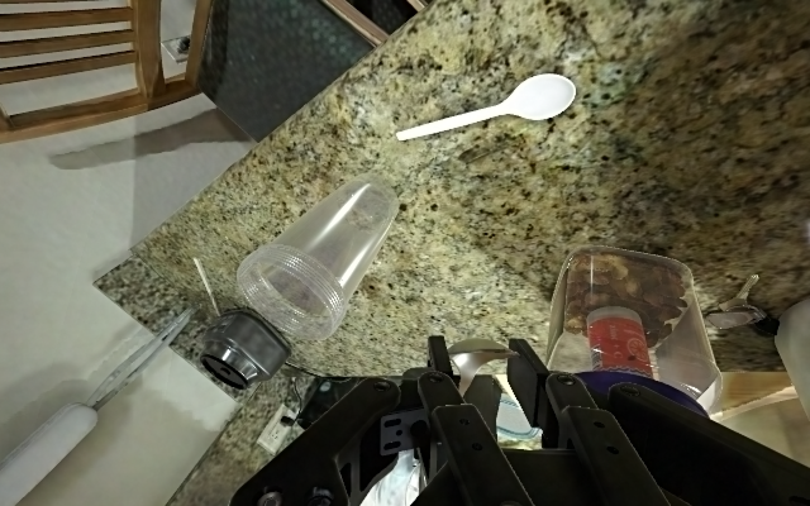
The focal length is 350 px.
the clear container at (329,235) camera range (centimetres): 32
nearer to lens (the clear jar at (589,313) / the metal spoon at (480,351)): metal spoon
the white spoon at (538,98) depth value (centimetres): 30
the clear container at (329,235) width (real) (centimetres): 9
